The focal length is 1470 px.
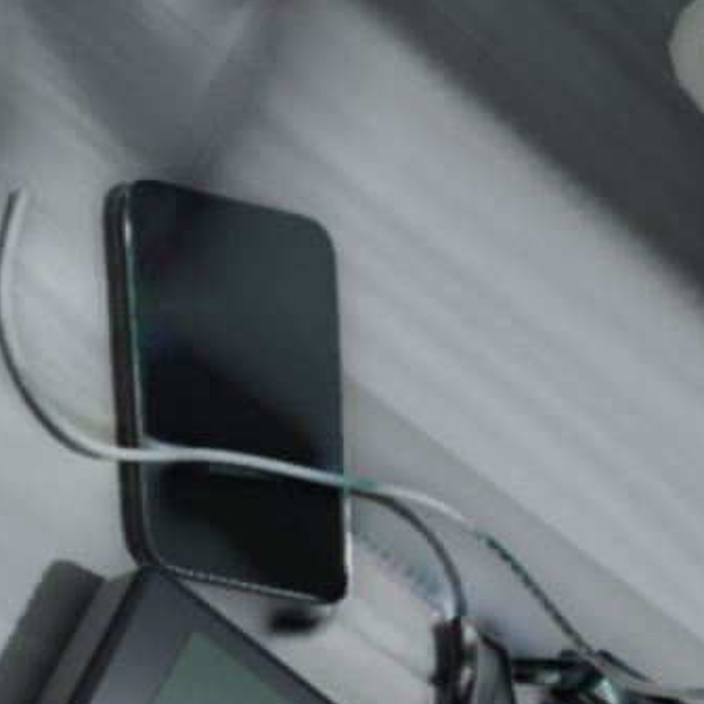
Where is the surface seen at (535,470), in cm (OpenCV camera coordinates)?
(6.7, 4.4, 55.3)

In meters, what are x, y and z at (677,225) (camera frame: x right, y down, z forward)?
(0.131, -0.050, 0.624)

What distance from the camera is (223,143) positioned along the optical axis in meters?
0.518

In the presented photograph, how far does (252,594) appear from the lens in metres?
0.474

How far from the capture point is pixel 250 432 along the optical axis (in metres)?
0.483

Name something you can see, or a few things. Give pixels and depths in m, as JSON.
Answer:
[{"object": "black slab", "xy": [265, 319], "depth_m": 0.497}]

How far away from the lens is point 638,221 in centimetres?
61.2

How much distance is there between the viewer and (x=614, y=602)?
557mm

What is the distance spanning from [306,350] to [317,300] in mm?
19

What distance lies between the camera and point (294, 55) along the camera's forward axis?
0.544 meters

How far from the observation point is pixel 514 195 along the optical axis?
22.90 inches

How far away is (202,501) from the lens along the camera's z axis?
467mm

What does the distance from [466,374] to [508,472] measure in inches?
1.54
